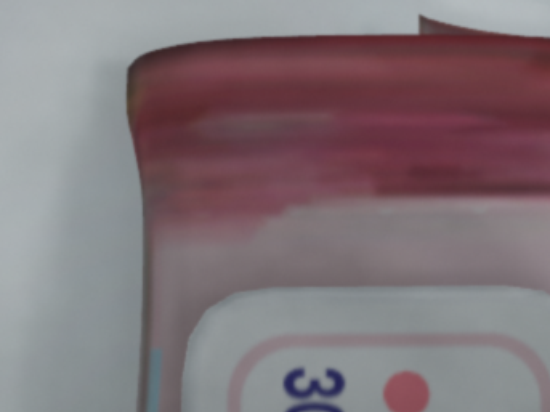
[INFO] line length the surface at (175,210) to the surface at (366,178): 3.4 cm
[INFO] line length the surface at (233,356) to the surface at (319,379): 1.5 cm
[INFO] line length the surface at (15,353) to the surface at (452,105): 9.3 cm
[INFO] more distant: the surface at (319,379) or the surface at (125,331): the surface at (125,331)
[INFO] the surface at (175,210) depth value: 13.4 cm
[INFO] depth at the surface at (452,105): 13.7 cm
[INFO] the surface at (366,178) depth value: 13.0 cm
